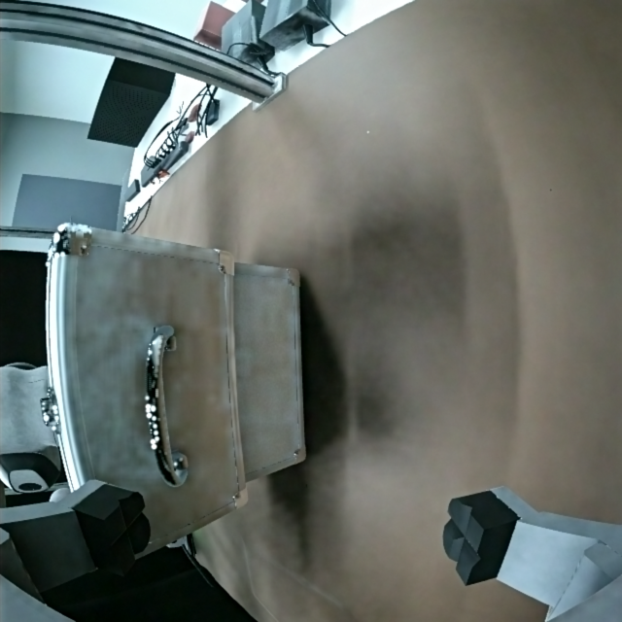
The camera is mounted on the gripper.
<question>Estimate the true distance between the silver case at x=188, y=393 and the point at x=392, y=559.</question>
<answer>30.7 cm</answer>
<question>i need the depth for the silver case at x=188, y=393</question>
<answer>22.4 cm</answer>
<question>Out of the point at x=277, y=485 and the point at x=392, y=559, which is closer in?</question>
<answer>the point at x=392, y=559</answer>
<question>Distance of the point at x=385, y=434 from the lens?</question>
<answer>30.0 cm</answer>
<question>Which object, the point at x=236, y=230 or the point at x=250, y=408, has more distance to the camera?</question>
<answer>the point at x=236, y=230</answer>
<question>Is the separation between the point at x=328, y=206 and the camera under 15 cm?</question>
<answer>no</answer>
